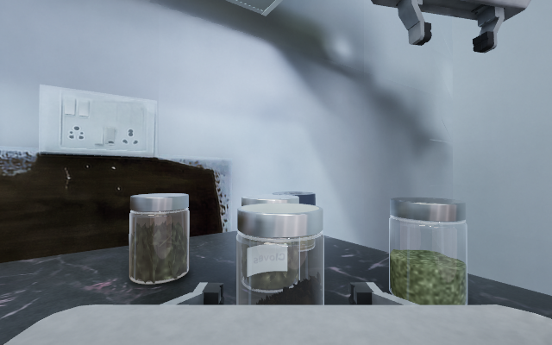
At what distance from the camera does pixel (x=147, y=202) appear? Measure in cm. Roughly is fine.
About 35 centimeters.
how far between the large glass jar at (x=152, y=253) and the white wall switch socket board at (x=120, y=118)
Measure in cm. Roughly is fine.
About 46 centimeters.
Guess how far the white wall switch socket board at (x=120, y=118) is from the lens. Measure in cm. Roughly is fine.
About 67 centimeters.
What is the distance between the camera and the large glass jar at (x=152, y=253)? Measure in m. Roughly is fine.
About 0.35 meters.
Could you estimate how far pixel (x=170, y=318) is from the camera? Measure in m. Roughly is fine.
About 0.10 meters.
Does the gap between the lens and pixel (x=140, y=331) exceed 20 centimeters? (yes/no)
No.
